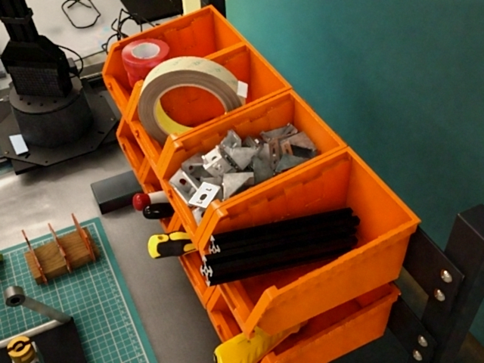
How wide does the black aluminium profile at pixel column 274, row 259 measure?
[A] 1.3 centimetres
[B] 2.7 centimetres
[B] 2.7 centimetres

If I'm looking through this camera, how far away is the black aluminium profile at pixel column 274, row 259?
[A] 49.8 centimetres
[B] 33.5 centimetres
[A] 49.8 centimetres

